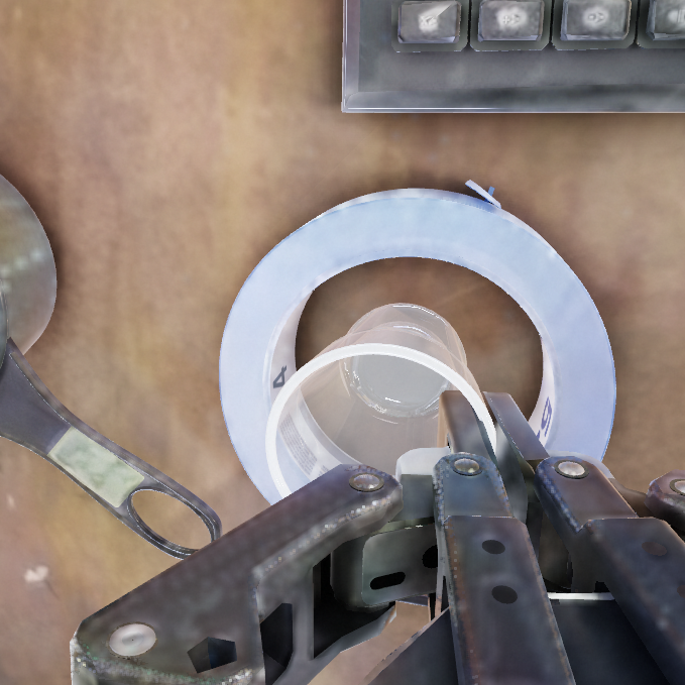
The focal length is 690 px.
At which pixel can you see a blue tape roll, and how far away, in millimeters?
(244, 395), 195 millimeters

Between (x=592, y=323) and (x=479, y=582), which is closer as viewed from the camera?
(x=479, y=582)

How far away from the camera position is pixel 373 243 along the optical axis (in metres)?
0.176

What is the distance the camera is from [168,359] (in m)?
0.227

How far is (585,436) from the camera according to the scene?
181 millimetres

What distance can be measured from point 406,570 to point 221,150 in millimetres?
136

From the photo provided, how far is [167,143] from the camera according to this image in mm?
205

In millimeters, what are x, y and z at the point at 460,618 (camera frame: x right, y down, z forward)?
(14, 32, 82)

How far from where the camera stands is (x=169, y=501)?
0.803ft

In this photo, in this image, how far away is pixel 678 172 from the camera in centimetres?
18.3

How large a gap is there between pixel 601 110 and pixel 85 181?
0.150 meters

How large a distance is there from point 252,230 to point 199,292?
27 mm

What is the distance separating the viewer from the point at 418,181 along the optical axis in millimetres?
196

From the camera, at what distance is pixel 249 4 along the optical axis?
0.620 feet

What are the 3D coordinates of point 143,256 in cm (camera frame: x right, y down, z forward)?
(-6.3, -2.7, 21.8)

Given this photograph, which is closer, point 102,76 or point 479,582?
point 479,582

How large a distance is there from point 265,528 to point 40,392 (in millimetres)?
117

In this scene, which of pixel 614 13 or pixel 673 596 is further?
pixel 614 13
